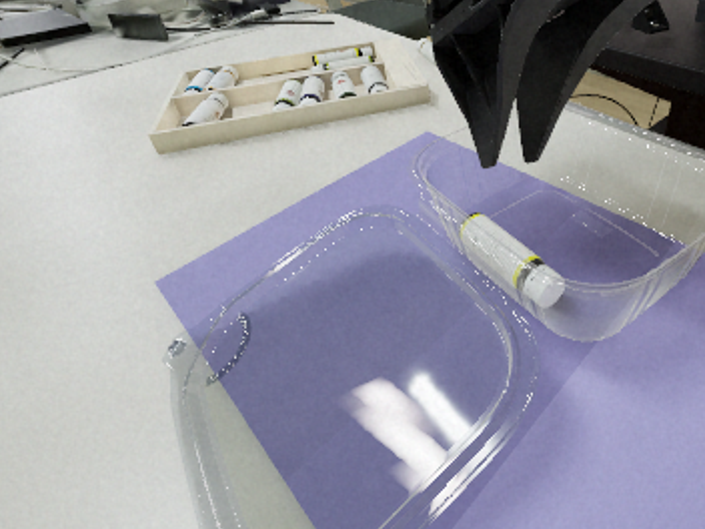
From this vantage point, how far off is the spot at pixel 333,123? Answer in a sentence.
The distance between the camera and the spot at pixel 333,123 comes out to 509 millimeters.
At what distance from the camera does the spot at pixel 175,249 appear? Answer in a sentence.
The spot at pixel 175,249 is at a depth of 403 millimeters.
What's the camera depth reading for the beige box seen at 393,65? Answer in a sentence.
Measured from the camera, the beige box seen at 393,65 is 540 millimeters away.
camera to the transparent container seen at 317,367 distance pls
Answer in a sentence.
Measured from the camera, the transparent container seen at 317,367 is 273 millimeters away.
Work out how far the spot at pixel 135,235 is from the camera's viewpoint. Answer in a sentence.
In this image, the depth of the spot at pixel 135,235 is roughly 428 millimeters.
